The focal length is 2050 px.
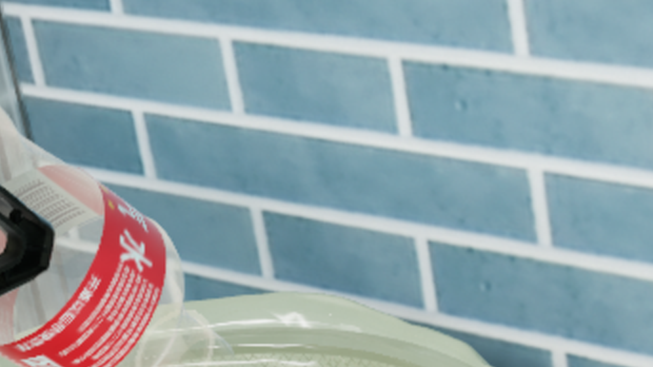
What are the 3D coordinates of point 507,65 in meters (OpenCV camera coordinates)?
(0.069, -0.045, 0.786)

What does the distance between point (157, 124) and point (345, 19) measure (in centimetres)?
13.5

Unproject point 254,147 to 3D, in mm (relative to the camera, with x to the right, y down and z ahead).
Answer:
(-32, -16, 893)

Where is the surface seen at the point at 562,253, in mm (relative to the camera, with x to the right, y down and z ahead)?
(93, 28, 807)

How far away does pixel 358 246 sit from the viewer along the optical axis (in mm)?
877

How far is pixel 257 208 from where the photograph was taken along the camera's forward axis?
0.907 meters

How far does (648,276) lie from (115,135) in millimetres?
281

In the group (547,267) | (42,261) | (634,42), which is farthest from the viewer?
(547,267)

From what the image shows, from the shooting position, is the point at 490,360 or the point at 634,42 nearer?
the point at 634,42

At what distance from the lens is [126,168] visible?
0.953 meters

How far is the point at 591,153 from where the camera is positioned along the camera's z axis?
0.778 metres

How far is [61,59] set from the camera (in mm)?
951

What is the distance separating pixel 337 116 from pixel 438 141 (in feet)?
0.168

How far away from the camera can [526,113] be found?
790 millimetres

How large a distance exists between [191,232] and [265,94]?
9.8cm

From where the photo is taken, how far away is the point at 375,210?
862 millimetres

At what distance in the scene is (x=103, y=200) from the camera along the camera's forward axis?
23.45 inches

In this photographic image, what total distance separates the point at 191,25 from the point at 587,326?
0.217 meters

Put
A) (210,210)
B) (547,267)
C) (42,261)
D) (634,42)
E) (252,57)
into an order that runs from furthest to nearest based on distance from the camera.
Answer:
(210,210) → (252,57) → (547,267) → (634,42) → (42,261)

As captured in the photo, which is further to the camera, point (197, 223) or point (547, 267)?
point (197, 223)

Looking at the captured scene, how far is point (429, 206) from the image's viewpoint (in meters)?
0.842

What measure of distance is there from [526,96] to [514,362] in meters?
0.124

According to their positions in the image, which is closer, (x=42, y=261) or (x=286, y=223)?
(x=42, y=261)
